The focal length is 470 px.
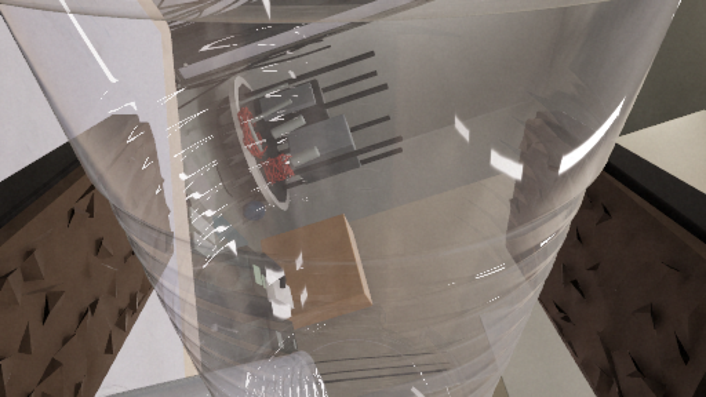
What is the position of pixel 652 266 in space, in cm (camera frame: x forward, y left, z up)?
(4.6, -2.9, -0.7)

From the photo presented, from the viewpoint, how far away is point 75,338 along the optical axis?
51 millimetres

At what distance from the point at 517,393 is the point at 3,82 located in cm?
163.9

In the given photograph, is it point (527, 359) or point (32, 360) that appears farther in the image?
point (527, 359)

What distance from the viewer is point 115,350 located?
2.45 inches

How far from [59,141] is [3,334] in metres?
0.401

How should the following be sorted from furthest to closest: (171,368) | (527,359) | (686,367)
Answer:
(527,359)
(171,368)
(686,367)

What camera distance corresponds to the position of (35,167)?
5.5 centimetres

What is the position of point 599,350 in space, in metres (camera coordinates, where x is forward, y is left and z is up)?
(0.056, -0.029, -0.018)

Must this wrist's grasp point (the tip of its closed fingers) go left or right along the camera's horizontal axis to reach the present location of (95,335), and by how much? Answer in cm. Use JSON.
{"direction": "left", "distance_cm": 2.9}

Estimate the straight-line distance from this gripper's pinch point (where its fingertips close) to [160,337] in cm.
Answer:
41.5

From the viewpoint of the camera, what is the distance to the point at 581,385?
1547 millimetres

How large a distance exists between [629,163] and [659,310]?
0.064ft

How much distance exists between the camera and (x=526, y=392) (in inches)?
61.68

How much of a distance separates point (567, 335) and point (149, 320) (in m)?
0.430

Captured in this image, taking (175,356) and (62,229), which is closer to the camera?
(62,229)

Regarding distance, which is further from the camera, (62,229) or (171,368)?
(171,368)

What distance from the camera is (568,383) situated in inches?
61.20

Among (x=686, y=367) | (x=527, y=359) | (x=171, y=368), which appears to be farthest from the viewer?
(x=527, y=359)

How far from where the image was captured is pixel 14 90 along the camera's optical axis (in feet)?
1.138

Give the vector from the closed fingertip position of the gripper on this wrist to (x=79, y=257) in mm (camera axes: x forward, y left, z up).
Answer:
(-28, 29, -8)

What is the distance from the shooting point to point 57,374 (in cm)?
4.8

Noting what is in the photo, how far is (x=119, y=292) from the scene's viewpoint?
0.064 metres

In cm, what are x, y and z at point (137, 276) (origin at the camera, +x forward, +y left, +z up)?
(6.9, 3.1, -1.1)

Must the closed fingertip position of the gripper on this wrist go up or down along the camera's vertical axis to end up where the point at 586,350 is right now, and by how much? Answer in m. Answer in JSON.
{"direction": "down", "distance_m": 0.021}
